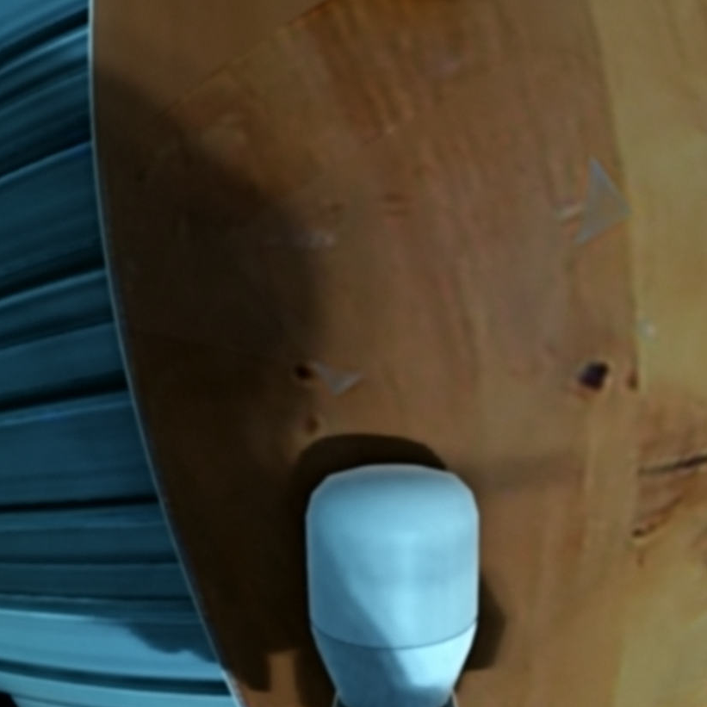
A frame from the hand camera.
Q: Farther one, the spot at pixel (30, 567) or the spot at pixel (431, 641)?
[A] the spot at pixel (431, 641)
[B] the spot at pixel (30, 567)
A: [B]
Q: Is the spot at pixel (400, 642) nearer the camera than the spot at pixel (77, 557), or is it the reverse?
[A] the spot at pixel (400, 642)
[B] the spot at pixel (77, 557)
A: [A]
Q: How far does the spot at pixel (327, 537) lie from the point of view of this shot?
[A] 7 inches
[B] 3 inches
[C] 5 inches
A: [C]
Q: Checking: how far is the spot at pixel (53, 654) from my camera right now?
[A] 4 inches
[B] 2 inches
[C] 8 inches
A: [C]
